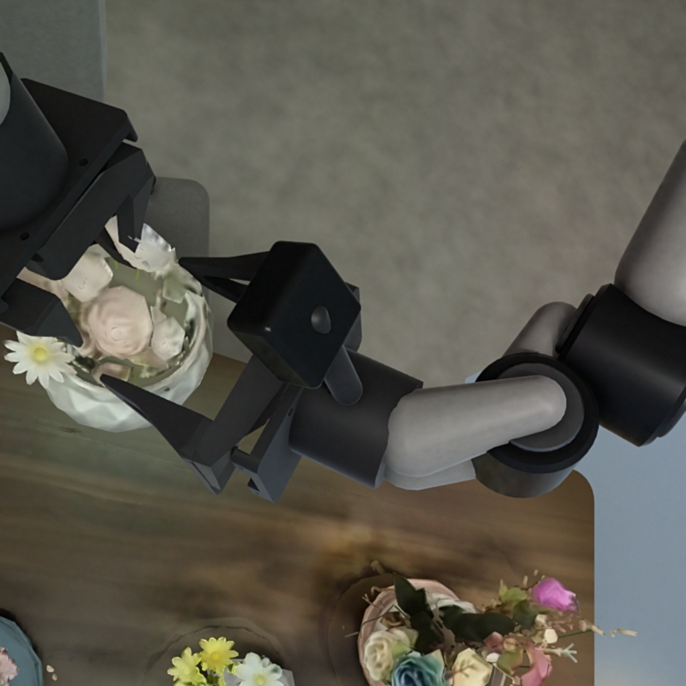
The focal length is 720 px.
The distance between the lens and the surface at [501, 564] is 69 cm.
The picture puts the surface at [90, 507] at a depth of 60 cm.
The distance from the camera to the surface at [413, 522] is 68 cm.
